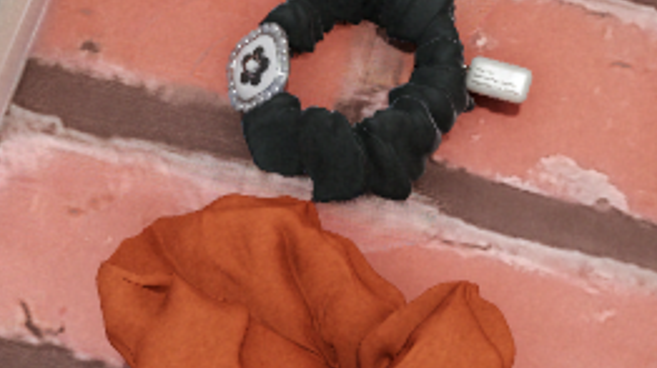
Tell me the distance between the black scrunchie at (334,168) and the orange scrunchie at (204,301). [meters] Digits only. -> 0.079
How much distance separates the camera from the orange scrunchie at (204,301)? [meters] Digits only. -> 0.255
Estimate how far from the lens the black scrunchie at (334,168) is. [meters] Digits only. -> 0.324
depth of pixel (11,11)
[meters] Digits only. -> 0.323
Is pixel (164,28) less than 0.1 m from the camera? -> no
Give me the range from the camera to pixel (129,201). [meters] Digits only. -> 0.325
